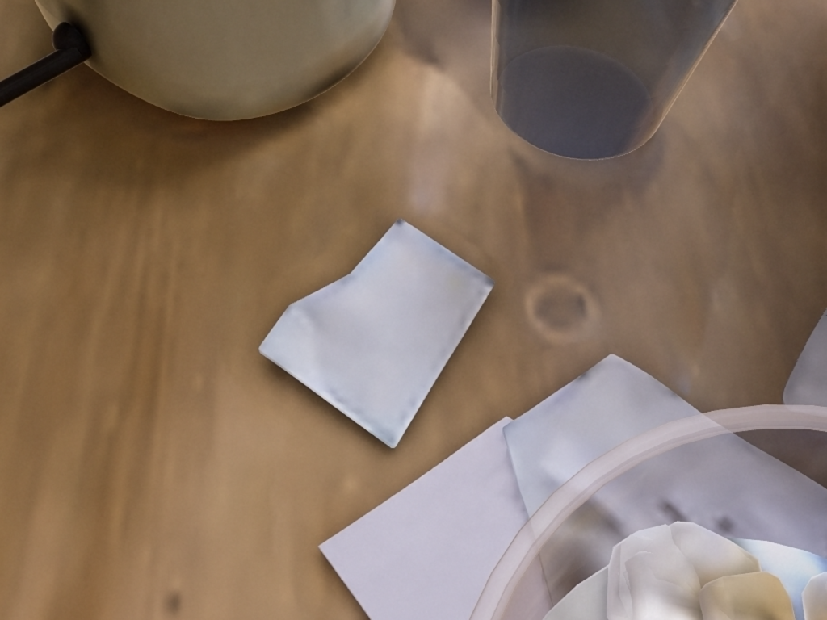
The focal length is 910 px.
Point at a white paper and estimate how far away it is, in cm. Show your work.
Position in the image: (402, 283)
Edges: (326, 286), (444, 365)
Apparent size = √((444 − 326)² + (365 − 286)²) = 142 px
Real size ≈ 4.1 cm
Depth = focal length × real size / apparent size = 910 × 4.1 / 142 = 26.3 cm
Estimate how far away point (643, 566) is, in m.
0.124
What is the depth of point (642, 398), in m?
0.239
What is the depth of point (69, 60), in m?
0.280
